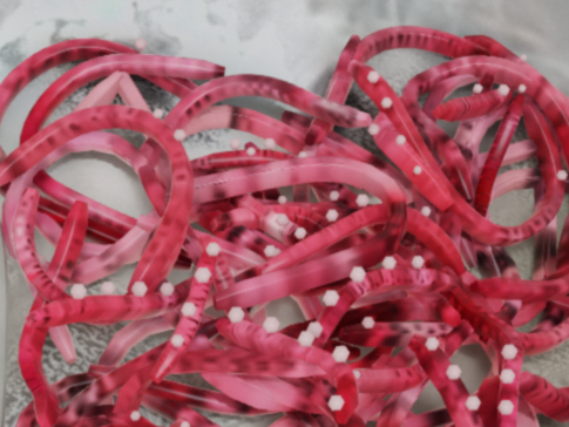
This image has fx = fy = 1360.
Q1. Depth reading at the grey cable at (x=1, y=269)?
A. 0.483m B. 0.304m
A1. A

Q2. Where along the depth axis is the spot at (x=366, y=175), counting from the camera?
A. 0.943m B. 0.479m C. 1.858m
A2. B

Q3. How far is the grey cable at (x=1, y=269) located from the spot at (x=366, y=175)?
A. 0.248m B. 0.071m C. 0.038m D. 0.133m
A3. D

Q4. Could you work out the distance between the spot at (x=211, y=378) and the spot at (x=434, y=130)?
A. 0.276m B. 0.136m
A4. B

